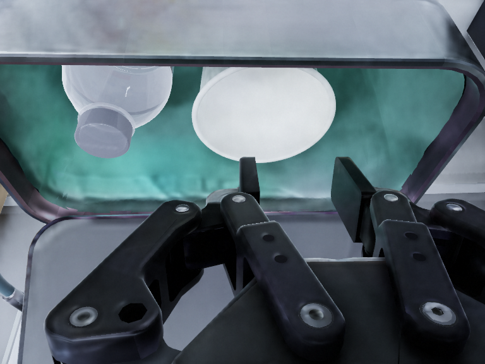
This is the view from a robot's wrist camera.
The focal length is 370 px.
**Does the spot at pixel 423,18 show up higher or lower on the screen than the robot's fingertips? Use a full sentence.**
The spot at pixel 423,18 is higher in the frame.

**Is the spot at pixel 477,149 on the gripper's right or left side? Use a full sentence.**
The spot at pixel 477,149 is positioned to the gripper's right.

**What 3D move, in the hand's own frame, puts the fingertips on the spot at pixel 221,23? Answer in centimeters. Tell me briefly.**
You'd move 3.1 centimeters left, 6.4 centimeters up and 1.1 centimeters forward.

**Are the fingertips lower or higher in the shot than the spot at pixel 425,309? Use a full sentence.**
In the shot, the fingertips appear higher than the spot at pixel 425,309.

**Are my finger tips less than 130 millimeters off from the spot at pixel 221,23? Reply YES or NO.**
YES.

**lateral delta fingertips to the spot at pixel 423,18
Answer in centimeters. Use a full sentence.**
Measured sideways from the fingers, the position of the spot at pixel 423,18 is 5.6 centimeters right.

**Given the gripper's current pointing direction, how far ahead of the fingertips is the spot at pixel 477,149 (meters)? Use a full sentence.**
To be level with the spot at pixel 477,149, the gripper must still advance 0.250 meters.

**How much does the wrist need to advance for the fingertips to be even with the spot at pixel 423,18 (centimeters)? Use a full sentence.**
Projected onto the approach axis, the distance from the fingertips to the spot at pixel 423,18 comes to 1.7 centimeters.

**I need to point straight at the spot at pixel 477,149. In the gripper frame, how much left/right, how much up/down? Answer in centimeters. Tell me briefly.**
Move the gripper 26.8 centimeters right and 9.0 centimeters down.

